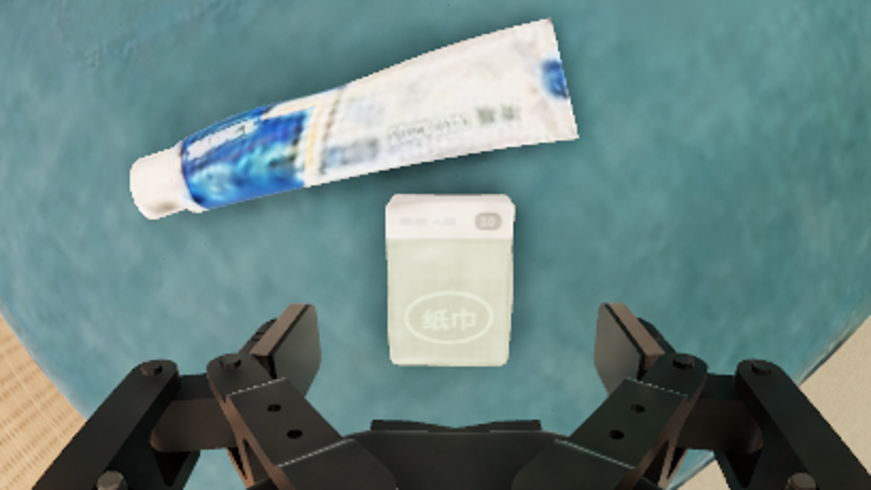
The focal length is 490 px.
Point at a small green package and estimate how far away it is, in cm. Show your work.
Position in the image: (431, 250)
Opposite edges: (388, 280), (512, 280)
Size in the image = 512 − 388 = 124 px
Actual size ≈ 5.3 cm
Depth = focal length × actual size / size in the image = 490 × 5.3 / 124 = 20.9 cm
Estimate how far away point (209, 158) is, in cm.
17.9
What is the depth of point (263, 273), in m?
0.232
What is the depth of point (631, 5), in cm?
20.0
